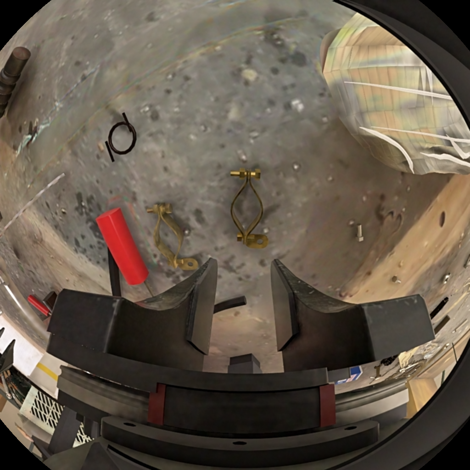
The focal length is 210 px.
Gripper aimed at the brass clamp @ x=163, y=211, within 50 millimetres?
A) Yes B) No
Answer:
B) No
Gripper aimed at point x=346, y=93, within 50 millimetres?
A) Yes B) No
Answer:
B) No
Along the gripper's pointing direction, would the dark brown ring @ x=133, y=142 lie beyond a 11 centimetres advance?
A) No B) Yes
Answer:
A) No
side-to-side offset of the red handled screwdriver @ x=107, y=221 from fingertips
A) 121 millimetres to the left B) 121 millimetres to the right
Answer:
A) 121 millimetres to the left
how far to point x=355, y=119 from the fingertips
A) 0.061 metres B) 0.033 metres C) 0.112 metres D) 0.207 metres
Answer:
C) 0.112 metres
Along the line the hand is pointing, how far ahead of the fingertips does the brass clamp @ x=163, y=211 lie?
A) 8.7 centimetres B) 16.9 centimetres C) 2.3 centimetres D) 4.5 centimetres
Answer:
D) 4.5 centimetres
